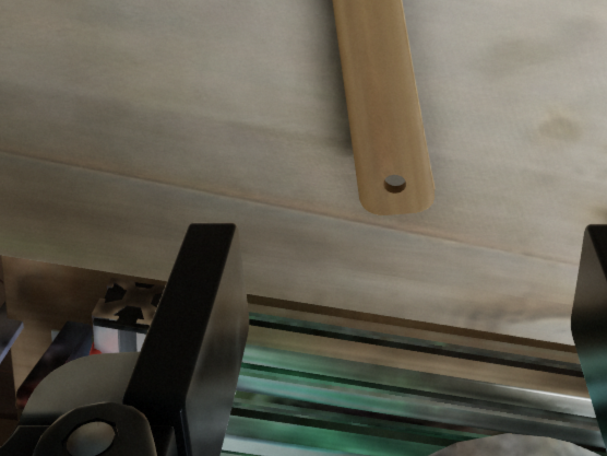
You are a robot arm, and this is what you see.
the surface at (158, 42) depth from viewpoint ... 31.9 centimeters
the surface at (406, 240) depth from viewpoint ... 35.8 centimeters
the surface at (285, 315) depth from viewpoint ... 47.7 centimeters
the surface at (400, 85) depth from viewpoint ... 28.7 centimeters
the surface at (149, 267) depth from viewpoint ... 38.9 centimeters
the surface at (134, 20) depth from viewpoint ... 31.5 centimeters
